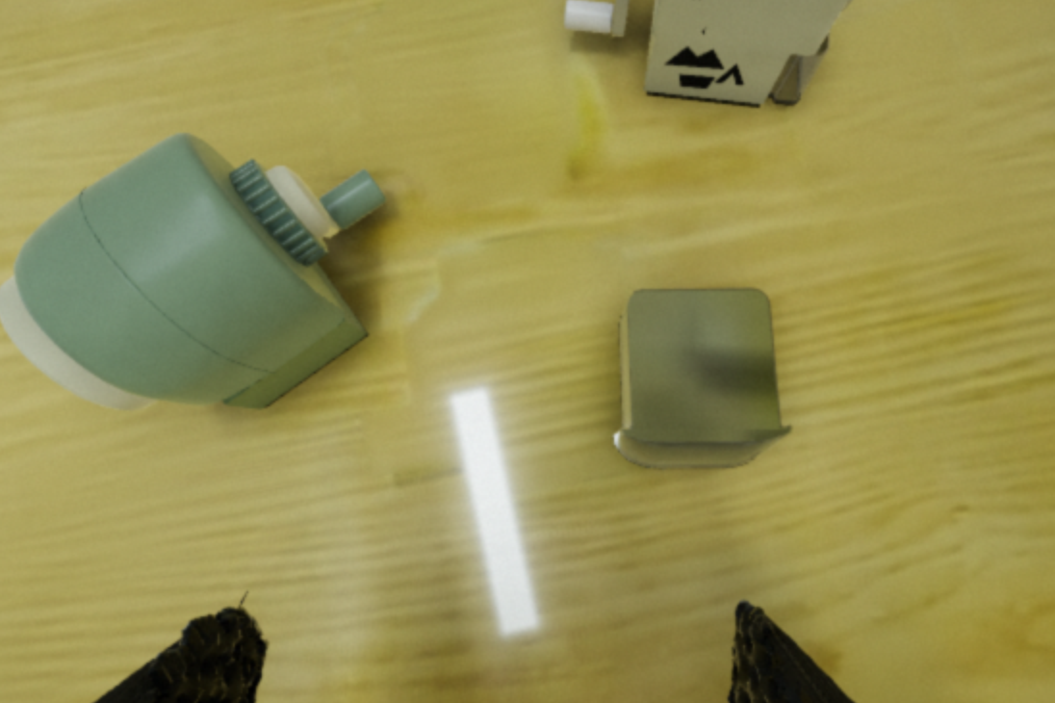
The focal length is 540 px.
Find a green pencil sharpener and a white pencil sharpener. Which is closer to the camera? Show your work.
Green pencil sharpener: at (228, 324), depth ≈ 14.6 cm
White pencil sharpener: at (759, 2), depth ≈ 17.6 cm
Depths: 14.6 < 17.6
Answer: green pencil sharpener
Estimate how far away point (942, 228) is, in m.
0.21
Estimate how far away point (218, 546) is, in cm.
19.4
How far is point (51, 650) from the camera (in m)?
0.19
